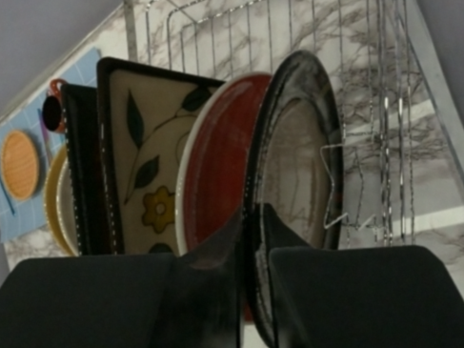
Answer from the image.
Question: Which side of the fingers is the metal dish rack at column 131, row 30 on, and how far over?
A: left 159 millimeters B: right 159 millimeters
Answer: A

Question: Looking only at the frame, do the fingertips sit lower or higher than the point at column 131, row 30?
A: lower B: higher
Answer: A

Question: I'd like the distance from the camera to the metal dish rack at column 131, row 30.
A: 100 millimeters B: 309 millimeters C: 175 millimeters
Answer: B

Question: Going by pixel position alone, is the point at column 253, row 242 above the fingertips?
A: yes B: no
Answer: B

